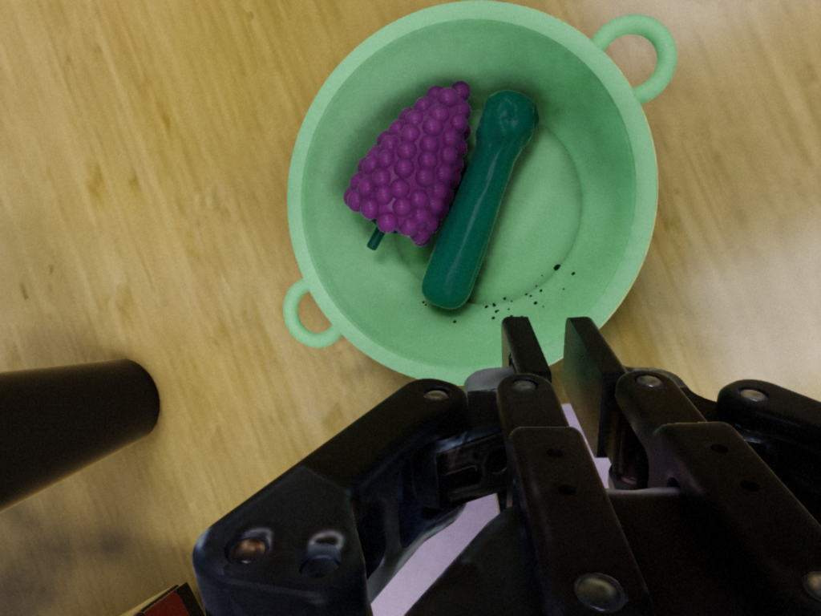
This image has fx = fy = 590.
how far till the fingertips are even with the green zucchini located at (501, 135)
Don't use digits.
One hundred twenty millimetres.

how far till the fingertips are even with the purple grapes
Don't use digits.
One hundred twenty-one millimetres.

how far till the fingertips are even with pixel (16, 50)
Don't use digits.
Two hundred sixty-five millimetres.

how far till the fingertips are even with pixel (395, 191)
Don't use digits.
One hundred sixteen millimetres.

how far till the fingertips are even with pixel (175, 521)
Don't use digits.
One hundred fifty millimetres.

